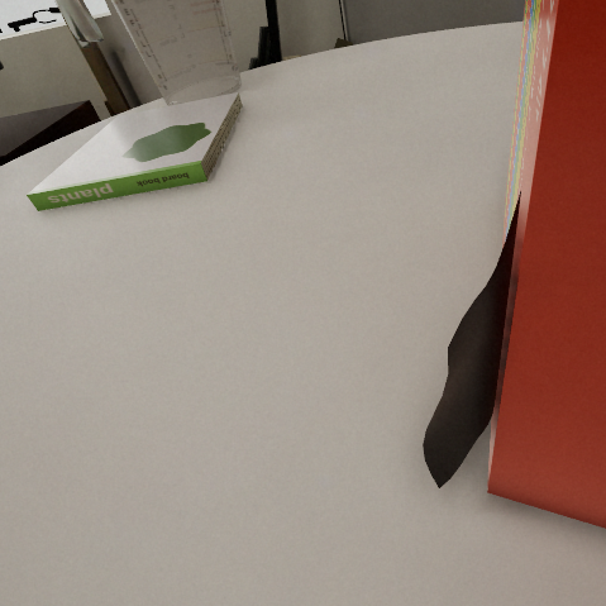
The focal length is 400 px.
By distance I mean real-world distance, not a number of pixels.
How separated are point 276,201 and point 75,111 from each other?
119.3 cm

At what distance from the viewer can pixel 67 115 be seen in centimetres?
104.0

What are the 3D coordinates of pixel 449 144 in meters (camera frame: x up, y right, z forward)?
(0.076, 0.070, 0.175)

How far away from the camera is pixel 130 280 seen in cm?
15.5

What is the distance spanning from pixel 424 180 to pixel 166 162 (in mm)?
133

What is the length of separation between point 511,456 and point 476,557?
2.1cm

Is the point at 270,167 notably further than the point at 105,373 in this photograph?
Yes

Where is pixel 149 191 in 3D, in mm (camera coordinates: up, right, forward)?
(61, -81, 208)

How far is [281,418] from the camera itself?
0.10 meters

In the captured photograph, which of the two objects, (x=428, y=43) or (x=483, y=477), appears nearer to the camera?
(x=483, y=477)

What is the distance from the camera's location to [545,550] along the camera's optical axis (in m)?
0.07

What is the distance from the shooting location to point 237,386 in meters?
0.11

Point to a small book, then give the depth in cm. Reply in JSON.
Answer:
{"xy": [165, 137], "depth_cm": 23.4}

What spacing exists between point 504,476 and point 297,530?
1.57 inches

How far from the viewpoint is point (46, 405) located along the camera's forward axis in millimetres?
122

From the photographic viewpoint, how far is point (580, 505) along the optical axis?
0.07 meters

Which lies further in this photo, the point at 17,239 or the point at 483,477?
the point at 17,239

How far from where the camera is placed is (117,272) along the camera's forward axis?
16.1cm

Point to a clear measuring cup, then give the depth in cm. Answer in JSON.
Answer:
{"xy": [173, 23], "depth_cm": 25.9}
